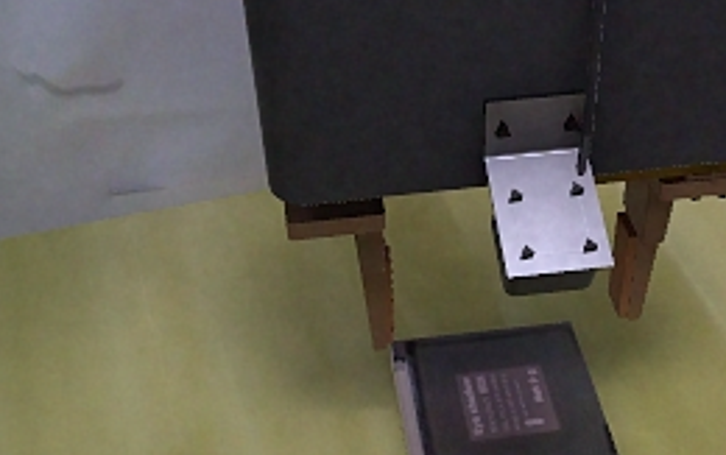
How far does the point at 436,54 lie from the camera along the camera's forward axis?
0.944 feet

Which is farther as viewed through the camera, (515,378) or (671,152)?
(515,378)

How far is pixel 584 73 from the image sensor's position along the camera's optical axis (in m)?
0.30

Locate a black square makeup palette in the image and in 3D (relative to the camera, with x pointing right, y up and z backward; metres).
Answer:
(501, 442), at (0.044, -0.068, -0.380)

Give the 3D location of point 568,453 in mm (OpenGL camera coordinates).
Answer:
(65, -71, -375)

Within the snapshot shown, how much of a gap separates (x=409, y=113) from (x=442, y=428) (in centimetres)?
12.8

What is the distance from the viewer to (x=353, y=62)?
287mm

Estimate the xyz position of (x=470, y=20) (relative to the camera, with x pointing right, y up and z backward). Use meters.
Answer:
(0.026, 0.050, -0.282)

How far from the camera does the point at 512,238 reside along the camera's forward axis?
296 millimetres

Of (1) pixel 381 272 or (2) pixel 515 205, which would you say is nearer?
(2) pixel 515 205

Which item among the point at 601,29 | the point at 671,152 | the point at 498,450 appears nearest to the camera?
the point at 601,29

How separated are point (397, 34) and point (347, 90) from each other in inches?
0.78

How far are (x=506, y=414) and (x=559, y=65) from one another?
0.14 meters

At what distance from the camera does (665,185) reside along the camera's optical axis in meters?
0.33

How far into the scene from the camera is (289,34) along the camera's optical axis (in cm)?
28.0

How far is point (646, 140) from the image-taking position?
0.31 meters

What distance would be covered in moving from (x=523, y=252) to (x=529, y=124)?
34 mm

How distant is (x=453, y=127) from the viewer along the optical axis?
303 mm
